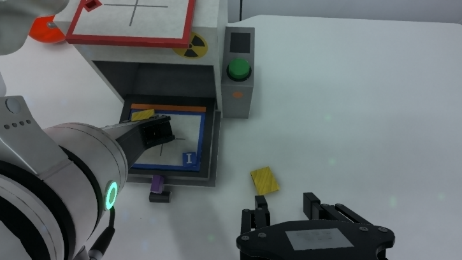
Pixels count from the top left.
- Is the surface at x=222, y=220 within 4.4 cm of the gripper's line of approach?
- No.
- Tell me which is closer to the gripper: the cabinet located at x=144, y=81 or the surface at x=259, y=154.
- The answer is the surface at x=259, y=154.
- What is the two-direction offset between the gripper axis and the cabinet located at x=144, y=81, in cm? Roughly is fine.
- Aligning the claw with the cabinet located at x=144, y=81 in the gripper frame takes 17 cm to the left and 12 cm up.
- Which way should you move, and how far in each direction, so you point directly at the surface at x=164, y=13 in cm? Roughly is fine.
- Shift it 10 cm to the left and 16 cm up.
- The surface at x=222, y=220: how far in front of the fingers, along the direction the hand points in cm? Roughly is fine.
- 9 cm more.
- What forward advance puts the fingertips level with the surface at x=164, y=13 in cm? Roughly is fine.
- About 2 cm along the axis.
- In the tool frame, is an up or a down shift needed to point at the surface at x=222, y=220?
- In the gripper's own frame, pointing straight at the surface at x=222, y=220 requires the gripper to move down.
